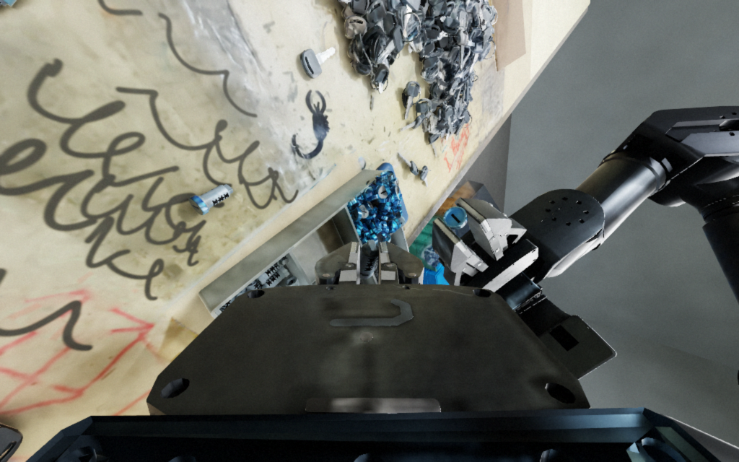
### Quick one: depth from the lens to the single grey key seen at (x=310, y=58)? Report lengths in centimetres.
Around 26.9 cm.

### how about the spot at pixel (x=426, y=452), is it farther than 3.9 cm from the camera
No

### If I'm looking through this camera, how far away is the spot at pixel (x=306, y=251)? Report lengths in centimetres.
About 32.0 cm from the camera.

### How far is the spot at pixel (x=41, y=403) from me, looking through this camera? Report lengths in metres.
Around 0.184 m.

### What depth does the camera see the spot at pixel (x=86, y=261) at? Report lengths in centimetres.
Roughly 18.6 cm from the viewpoint.

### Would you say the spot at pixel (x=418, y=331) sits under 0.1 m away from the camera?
Yes

